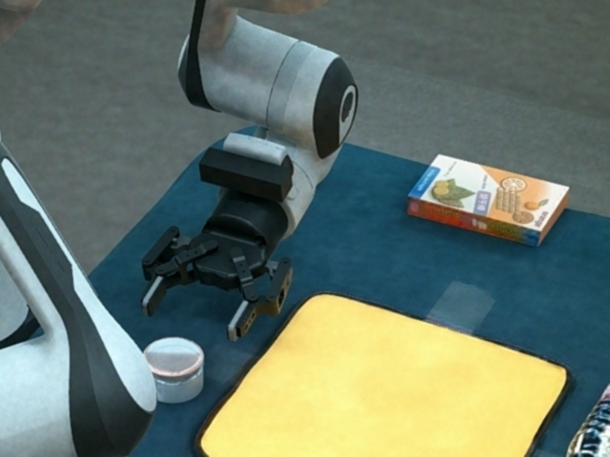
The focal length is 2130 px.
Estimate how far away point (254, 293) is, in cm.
208.9
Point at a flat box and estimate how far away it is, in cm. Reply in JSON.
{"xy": [484, 209], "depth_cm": 231.1}
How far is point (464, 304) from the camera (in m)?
2.210
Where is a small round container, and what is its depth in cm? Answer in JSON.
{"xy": [165, 389], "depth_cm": 206.7}
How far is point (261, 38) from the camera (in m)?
2.157
